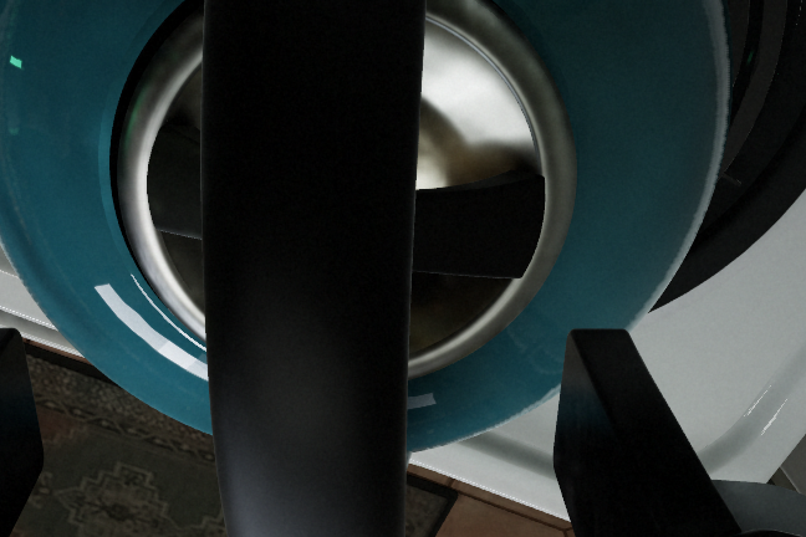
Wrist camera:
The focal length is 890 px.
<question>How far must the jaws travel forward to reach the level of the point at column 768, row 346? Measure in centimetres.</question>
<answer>Around 19.5 cm to go.</answer>
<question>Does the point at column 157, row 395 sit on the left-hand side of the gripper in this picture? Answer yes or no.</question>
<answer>Yes.</answer>
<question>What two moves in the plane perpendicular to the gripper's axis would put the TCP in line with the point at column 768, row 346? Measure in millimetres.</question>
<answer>Move the gripper 167 mm right and 113 mm down.</answer>
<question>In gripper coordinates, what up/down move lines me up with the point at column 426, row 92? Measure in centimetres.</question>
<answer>The up/down move of the end effector in its own frame that lines it up with the point at column 426, row 92 is 1.7 cm up.</answer>
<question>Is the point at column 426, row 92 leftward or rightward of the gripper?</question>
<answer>Pretty sure it's right.</answer>
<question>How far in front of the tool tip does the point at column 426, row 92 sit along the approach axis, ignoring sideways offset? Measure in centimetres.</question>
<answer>The point at column 426, row 92: 8.1 cm.</answer>
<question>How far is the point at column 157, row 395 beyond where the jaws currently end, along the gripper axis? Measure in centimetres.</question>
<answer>That'd be 8.5 cm.</answer>
